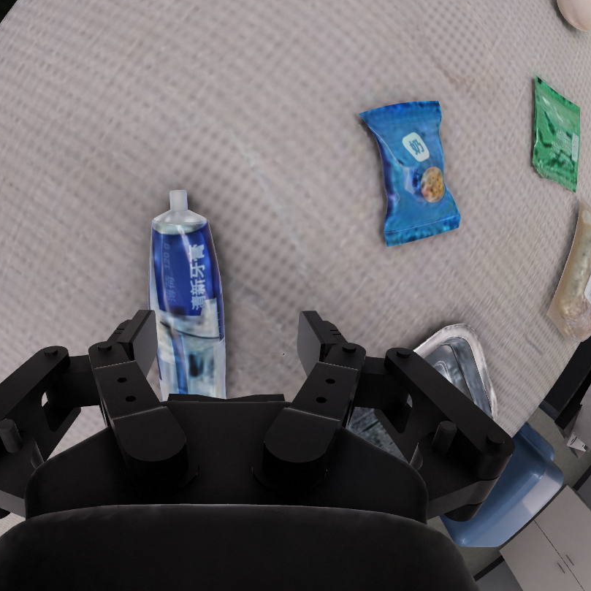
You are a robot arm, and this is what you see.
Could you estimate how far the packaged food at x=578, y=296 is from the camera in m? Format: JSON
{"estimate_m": 0.268}

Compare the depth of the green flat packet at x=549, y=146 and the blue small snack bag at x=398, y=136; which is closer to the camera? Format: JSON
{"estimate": "blue small snack bag"}

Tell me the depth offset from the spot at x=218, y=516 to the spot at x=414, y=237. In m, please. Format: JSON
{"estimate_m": 0.216}

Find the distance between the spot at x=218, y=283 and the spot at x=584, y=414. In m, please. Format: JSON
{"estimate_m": 0.556}

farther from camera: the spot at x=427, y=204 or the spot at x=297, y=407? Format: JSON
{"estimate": "spot at x=427, y=204"}

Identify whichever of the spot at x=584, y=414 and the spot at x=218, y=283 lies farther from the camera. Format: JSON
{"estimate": "spot at x=584, y=414"}

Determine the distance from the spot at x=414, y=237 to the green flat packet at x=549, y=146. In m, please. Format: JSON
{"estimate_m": 0.188}

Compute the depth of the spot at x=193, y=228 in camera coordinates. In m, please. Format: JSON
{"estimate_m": 0.186}

